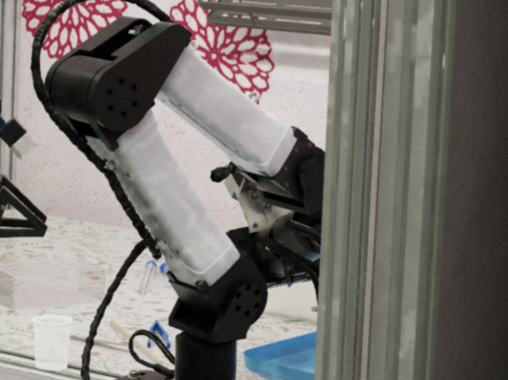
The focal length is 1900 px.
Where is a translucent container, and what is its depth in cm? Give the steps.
Position in the image: (54, 344)
Edge pixels: (34, 342), (69, 342)
Size in pixels = 69 − 34 = 35 px
True size ≈ 3.8 cm
Distance from the camera = focal length × true size / size in pixels = 1900 × 3.8 / 35 = 206.3 cm
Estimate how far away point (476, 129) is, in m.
1.62
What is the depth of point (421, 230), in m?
1.47
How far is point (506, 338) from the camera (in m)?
1.73
